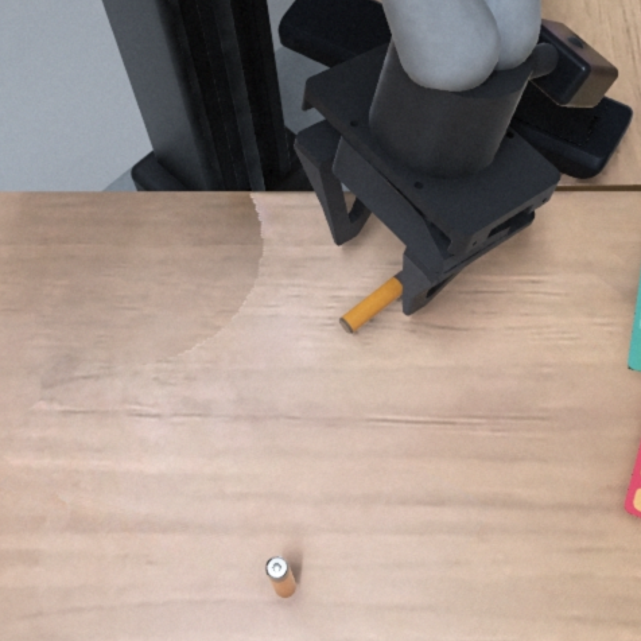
the orange battery located at <358, 319> depth (from camera) = 55.3 centimeters.
3D dist the spot at <115, 148> to the orange battery located at <358, 319> = 103.3 centimeters.
camera-to-spot at <163, 587> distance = 51.1 centimeters.
